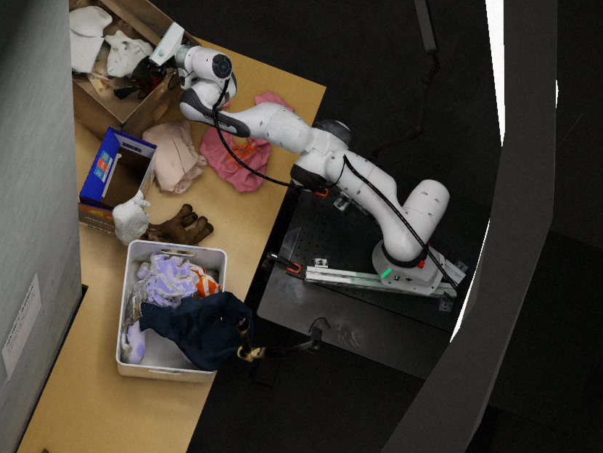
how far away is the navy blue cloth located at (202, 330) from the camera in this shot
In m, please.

4.10 m

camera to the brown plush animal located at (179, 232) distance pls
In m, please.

4.34 m

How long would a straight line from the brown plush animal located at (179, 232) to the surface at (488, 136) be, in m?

1.62 m

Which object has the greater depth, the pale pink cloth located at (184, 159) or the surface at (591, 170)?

the surface at (591, 170)

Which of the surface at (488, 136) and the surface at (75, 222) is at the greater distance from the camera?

the surface at (488, 136)

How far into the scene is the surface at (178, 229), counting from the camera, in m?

4.34 m

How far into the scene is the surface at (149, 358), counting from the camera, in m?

4.24 m

